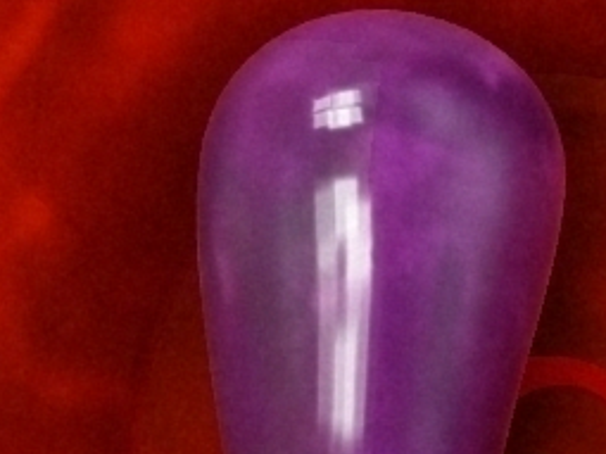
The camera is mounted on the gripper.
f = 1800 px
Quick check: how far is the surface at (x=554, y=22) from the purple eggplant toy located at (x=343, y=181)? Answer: 5.3 centimetres
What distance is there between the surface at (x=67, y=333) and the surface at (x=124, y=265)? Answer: 1.2 centimetres
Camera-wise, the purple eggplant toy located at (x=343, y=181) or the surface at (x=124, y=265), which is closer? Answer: The purple eggplant toy located at (x=343, y=181)
